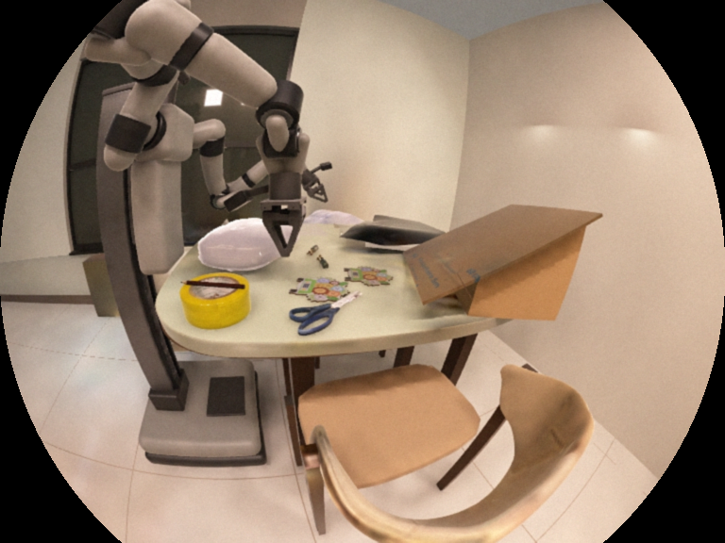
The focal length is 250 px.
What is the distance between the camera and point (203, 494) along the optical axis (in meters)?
0.49

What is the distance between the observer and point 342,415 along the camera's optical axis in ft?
1.66

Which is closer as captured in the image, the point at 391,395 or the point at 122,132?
the point at 122,132

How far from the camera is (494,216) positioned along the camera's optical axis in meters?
0.66

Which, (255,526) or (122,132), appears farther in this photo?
(255,526)

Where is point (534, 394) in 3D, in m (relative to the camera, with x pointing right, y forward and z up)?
(0.348, 0.379, -0.249)

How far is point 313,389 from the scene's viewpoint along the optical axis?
0.57 meters

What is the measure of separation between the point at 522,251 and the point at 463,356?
0.61 meters

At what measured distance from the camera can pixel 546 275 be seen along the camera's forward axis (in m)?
0.40

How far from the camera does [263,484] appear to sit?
2.004 feet

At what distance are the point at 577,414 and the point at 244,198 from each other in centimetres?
66.6

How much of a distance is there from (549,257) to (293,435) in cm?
80.9

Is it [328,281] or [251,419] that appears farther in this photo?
[251,419]

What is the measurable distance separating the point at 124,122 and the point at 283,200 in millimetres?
373

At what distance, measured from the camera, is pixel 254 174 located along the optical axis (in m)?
0.79

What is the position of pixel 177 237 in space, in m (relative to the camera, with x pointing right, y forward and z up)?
(-0.502, 0.543, 0.093)

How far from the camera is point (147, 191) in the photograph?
398 millimetres

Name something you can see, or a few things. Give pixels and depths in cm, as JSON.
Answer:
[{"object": "black mailing bag", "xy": [397, 231], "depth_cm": 78.2}, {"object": "cardboard box", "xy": [526, 281], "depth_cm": 41.0}, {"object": "blue handled scissors", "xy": [309, 319], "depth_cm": 36.3}, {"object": "light brown chair", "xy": [557, 426], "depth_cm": 28.1}, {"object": "green jeep cutout", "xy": [371, 273], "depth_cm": 58.0}]
